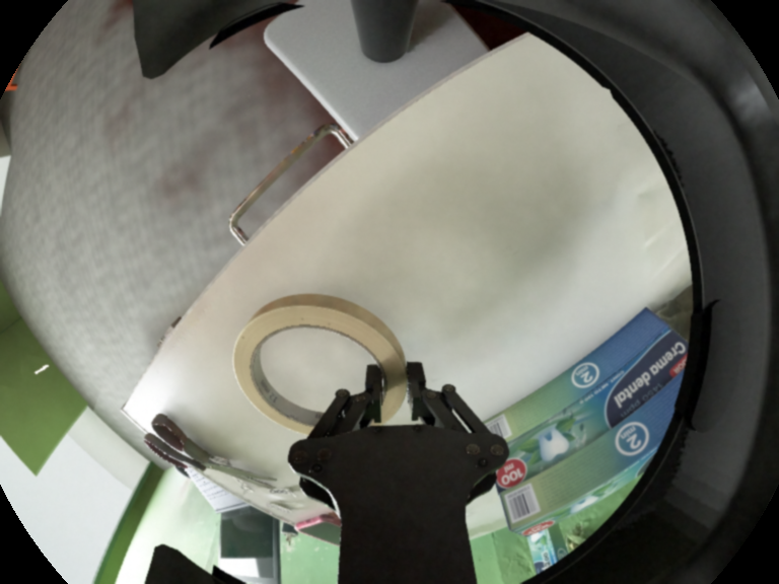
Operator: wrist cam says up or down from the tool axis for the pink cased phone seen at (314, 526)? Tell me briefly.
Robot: I'd say down.
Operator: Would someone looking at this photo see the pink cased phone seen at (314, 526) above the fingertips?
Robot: No.
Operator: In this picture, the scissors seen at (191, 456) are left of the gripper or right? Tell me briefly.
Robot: From what I can see, left.
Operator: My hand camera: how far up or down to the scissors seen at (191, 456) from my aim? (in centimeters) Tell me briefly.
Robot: That's 14.8 centimetres down, gripper frame.
